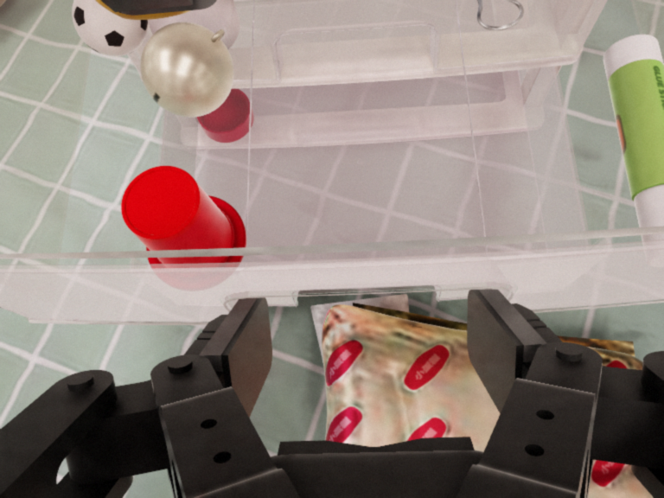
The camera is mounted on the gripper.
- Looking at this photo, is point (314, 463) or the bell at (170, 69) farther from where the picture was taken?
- The bell at (170, 69) is the farther one.
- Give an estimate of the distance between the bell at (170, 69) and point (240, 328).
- That's roughly 82 mm.
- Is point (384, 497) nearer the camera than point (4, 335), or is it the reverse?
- I'd say point (384, 497).
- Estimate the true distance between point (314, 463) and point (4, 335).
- Just about 287 mm.
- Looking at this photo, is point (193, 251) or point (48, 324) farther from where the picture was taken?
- I'd go with point (48, 324).
